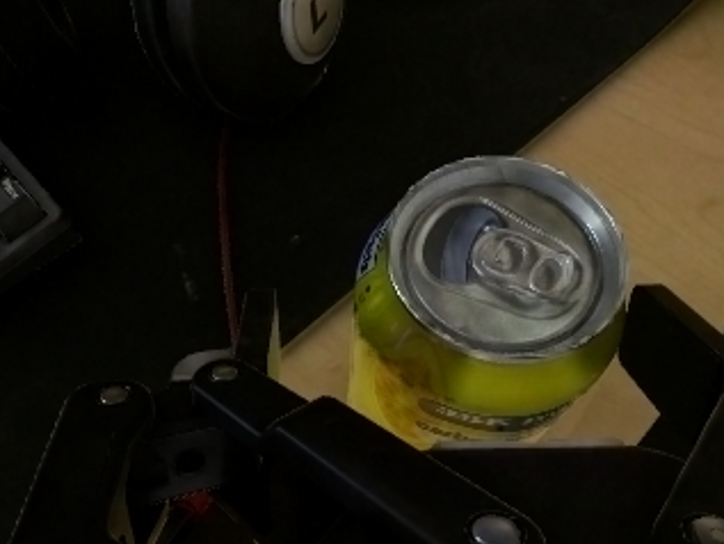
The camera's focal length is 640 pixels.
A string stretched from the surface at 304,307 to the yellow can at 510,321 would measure 144 mm.
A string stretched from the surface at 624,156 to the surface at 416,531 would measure 292 mm.
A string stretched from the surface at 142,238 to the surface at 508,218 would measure 188 mm.
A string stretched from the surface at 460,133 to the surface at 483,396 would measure 209 mm.
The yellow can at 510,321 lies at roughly 140 mm from the camera.
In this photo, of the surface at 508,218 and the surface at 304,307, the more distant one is the surface at 304,307.
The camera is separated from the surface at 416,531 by 73 mm.
